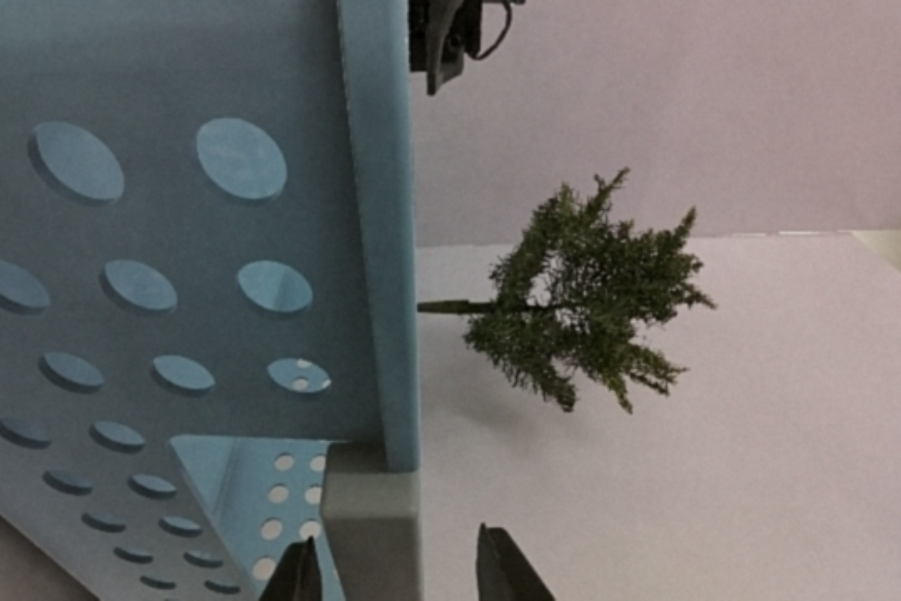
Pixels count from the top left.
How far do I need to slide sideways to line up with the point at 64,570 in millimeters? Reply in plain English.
Maybe 79mm left.

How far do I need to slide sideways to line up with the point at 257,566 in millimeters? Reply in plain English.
Maybe 67mm left.

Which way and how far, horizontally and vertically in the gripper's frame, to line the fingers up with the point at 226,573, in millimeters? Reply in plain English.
Go 37mm left and 16mm down.

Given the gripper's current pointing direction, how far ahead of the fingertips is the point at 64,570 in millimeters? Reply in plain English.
19mm from the fingertips.

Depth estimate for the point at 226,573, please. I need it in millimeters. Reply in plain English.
Somewhere near 109mm.

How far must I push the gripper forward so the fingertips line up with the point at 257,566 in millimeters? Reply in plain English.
107mm along the approach axis.

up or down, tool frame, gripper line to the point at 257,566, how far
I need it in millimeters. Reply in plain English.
156mm down.

